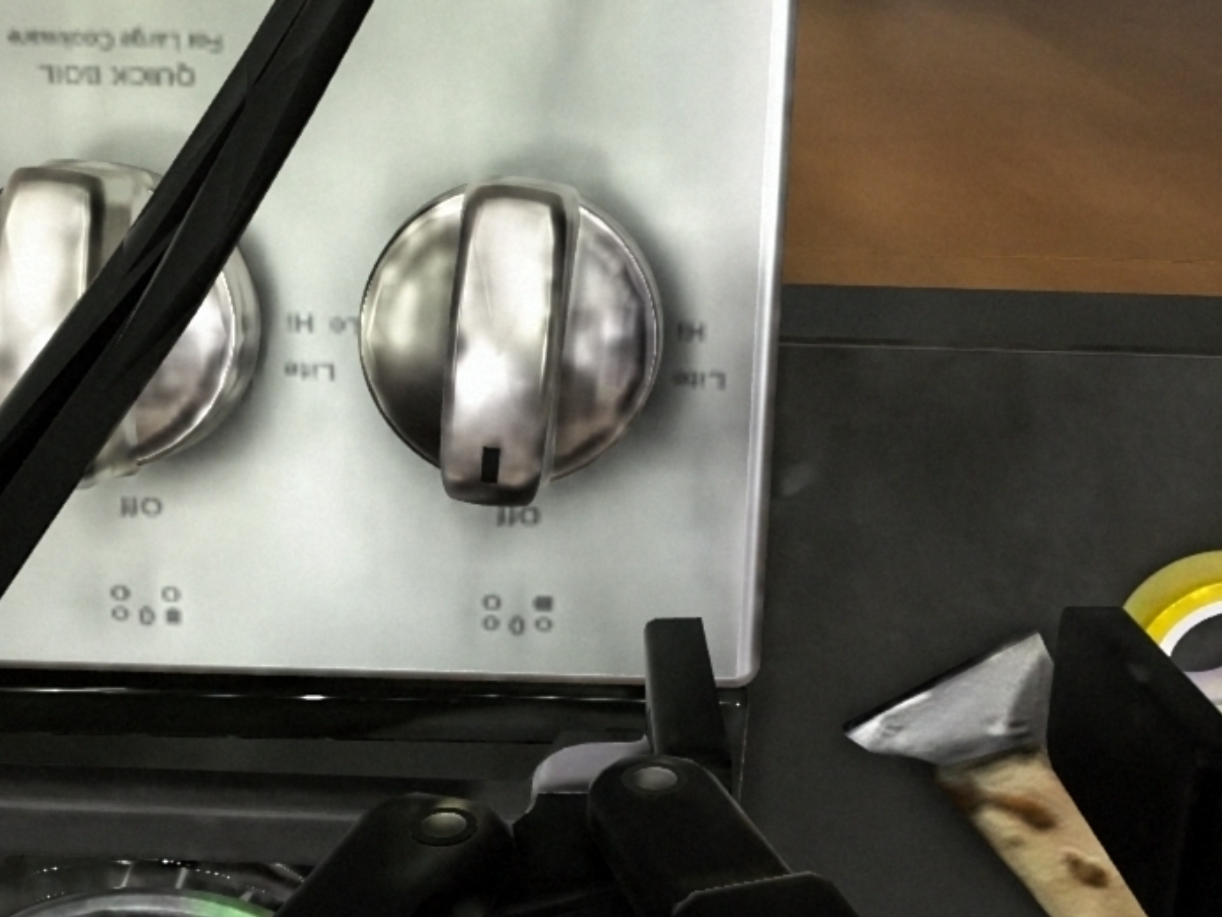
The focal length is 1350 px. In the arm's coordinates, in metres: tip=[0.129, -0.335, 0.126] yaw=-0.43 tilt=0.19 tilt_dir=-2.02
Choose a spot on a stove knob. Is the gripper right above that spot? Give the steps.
Stove knob: pixel (510, 376)
Going straight down, the gripper lands at: (729, 196)
Error right in the picture ≈ -0.046 m
Error up in the picture ≈ 0.019 m (measured in the arm's xy plane; from this camera angle, the point appears below the landing spot)
Picture right, in the arm's axes = (cos(yaw), sin(yaw)) = (cos(-0.43), sin(-0.43)) = (0.909, -0.417)
Picture up, in the arm's axes = (-sin(yaw), cos(yaw)) = (0.417, 0.909)
Move = error right * picture right + error up * picture up = -0.046 * (0.909, -0.417) + 0.019 * (0.417, 0.909) = (-0.034, 0.036) m
Target = tip + move = (0.129, -0.335) + (-0.034, 0.036) = (0.095, -0.299) m
Distance to move = sqrt((-0.034)^2 + 0.036^2) = 0.050 m
Lined up (within 0.02 m)? 0.050 >= 0.02, so no
